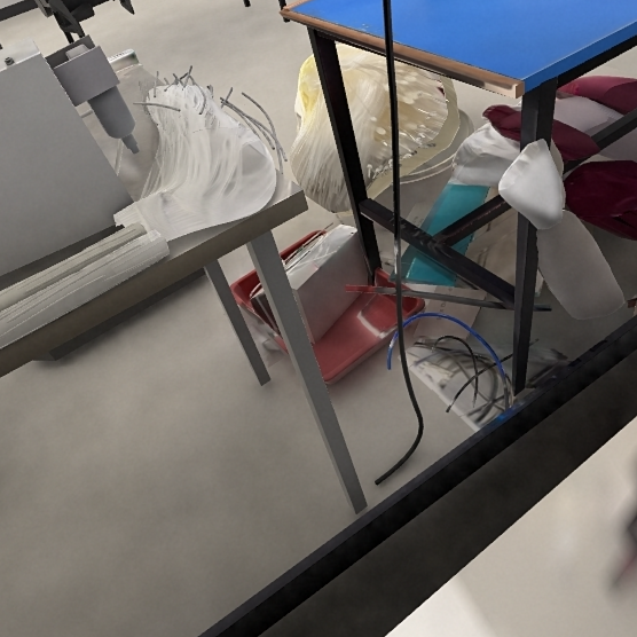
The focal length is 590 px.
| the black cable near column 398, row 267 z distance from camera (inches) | 37 |
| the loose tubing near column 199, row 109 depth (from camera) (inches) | 32 |
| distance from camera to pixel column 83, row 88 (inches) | 23 |
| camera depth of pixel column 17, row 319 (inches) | 22 |
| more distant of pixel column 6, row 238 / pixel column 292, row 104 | pixel column 292, row 104 |
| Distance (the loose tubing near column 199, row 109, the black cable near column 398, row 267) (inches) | 15 |
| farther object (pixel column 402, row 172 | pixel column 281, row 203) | pixel column 402, row 172 |
